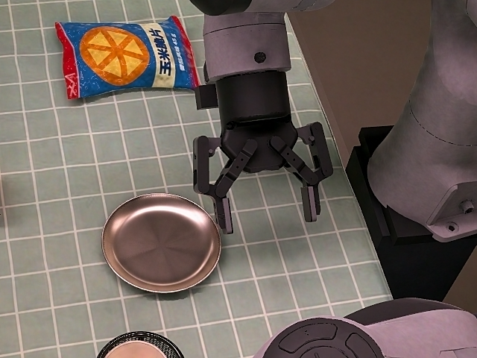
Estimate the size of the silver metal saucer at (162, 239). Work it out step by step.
True span: about 13.9 cm
Edge pixels: (101, 243), (221, 243)
Span in the image = 221 - 101 = 120 px
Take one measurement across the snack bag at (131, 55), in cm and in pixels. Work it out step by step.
True span: about 17.3 cm
Edge pixels: (62, 60), (192, 52)
Span in the image = sqrt((192 - 62)^2 + (60 - 52)^2) = 130 px
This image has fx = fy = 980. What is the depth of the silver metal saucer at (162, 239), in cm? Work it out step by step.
Distance = focal length * true span / span in the image = 980 * 13.9 / 120 = 113.5 cm
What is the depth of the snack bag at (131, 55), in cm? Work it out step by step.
Distance = focal length * true span / span in the image = 980 * 17.3 / 130 = 130.4 cm
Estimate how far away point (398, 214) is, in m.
1.192
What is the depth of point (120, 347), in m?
0.962
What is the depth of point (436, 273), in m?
1.302
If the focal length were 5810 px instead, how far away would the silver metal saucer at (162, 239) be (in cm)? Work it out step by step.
Distance = focal length * true span / span in the image = 5810 * 13.9 / 120 = 673.0 cm
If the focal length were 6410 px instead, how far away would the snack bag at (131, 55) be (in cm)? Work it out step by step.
Distance = focal length * true span / span in the image = 6410 * 17.3 / 130 = 853.0 cm
